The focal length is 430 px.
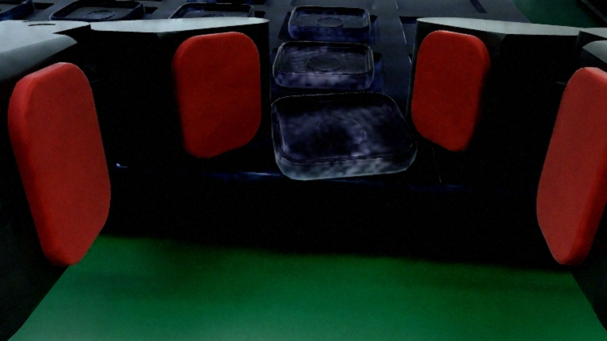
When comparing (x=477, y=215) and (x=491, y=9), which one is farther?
(x=491, y=9)

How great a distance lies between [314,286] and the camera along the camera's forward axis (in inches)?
5.47

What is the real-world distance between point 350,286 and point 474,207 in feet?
0.162

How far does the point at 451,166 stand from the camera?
0.156 metres

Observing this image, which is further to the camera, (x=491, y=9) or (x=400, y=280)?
(x=491, y=9)

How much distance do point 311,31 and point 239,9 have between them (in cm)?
6.2

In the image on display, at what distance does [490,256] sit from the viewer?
149 mm

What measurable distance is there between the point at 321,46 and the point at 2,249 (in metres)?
0.189

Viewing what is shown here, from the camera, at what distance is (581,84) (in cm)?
7.8

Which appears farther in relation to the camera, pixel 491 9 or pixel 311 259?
pixel 491 9

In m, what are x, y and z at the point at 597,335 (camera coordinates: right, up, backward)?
(0.087, -0.049, -0.126)

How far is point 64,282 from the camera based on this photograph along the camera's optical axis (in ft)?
0.458

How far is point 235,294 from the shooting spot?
5.36 inches

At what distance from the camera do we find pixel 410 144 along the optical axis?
0.476ft

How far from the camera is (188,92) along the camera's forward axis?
0.371 ft

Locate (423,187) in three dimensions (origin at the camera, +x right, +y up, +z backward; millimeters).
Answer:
(40, -6, -143)

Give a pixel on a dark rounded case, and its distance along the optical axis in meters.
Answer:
(351, 63), 0.215 meters

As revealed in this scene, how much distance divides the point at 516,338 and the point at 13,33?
0.491 feet
